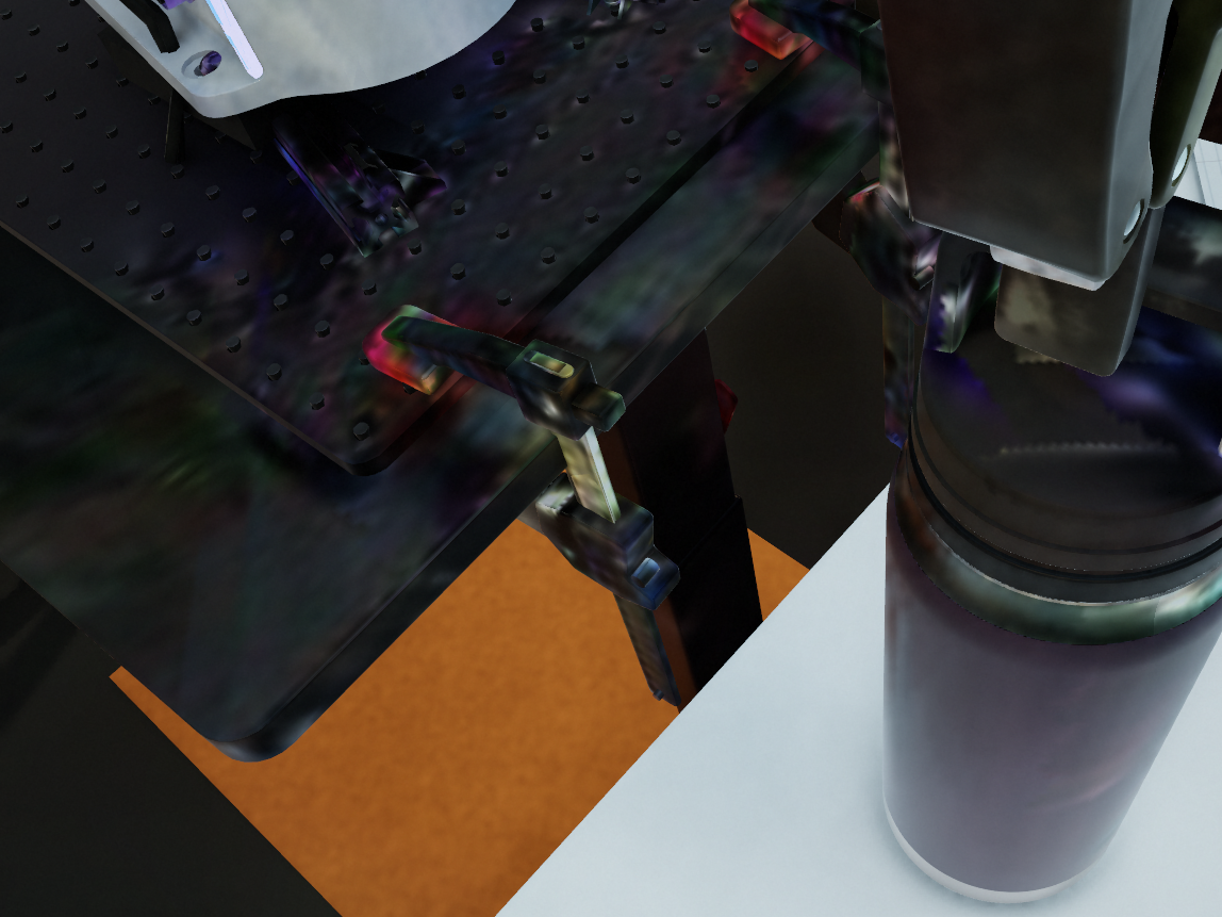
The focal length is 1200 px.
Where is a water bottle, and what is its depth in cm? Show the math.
Pixel: (1009, 798)
Opposite edges: (883, 657), (1179, 712)
Span in the image = sqrt((1179 - 883)^2 + (712 - 657)^2) = 301 px
True span ≈ 7.7 cm
Depth = focal length * true span / span in the image = 1200 * 7.7 / 301 = 30.7 cm
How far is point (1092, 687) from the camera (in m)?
0.275
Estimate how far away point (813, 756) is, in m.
0.471
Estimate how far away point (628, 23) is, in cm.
52.8
